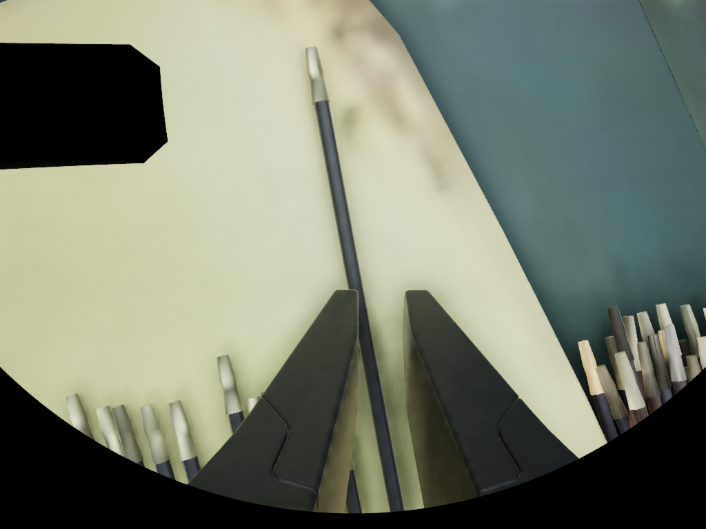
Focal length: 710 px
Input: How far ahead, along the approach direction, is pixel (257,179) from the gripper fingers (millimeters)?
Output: 17 millimeters.
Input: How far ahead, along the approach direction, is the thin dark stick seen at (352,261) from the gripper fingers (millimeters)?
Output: 7 millimeters.
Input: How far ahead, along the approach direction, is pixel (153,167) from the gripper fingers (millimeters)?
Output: 17 millimeters.
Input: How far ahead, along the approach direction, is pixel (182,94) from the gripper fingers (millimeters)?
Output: 26 millimeters.
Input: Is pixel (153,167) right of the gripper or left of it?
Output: Left.
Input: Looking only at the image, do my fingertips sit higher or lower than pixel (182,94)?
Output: Lower.
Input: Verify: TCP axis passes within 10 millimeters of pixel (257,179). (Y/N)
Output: N.
